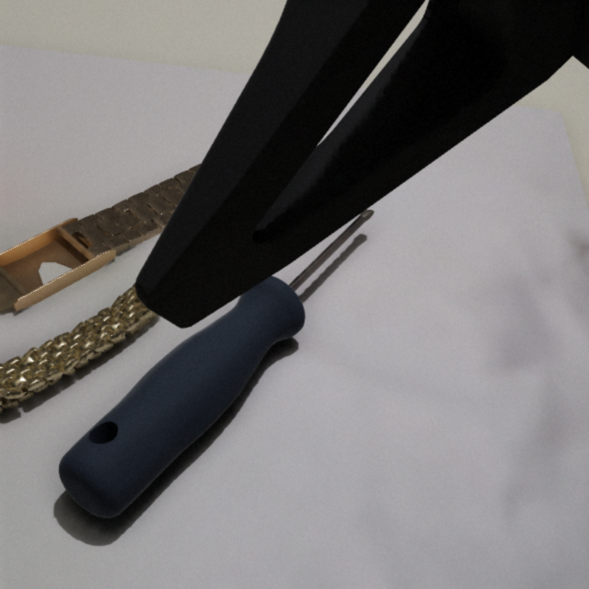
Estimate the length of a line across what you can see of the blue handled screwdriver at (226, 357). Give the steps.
Real size ≈ 2.2 cm
Endpoints: (199, 330), (248, 379)
Size in pixels = √((248 − 199)² + (379 − 330)²) = 69 px
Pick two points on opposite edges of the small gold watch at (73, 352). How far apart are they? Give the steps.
Real size ≈ 1.4 cm
Endpoints: (62, 333), (82, 366)
Size in pixels = √((82 − 62)² + (366 − 333)²) = 39 px
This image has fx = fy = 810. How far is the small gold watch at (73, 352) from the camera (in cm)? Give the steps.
Distance from the camera = focal length × real size / size in pixels = 810 × 1.4 / 39 = 29.1 cm
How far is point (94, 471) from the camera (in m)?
0.221
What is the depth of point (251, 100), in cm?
8.7
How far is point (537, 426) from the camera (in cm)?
27.0
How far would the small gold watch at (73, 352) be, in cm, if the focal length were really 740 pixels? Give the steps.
Distance from the camera = focal length × real size / size in pixels = 740 × 1.4 / 39 = 26.6 cm
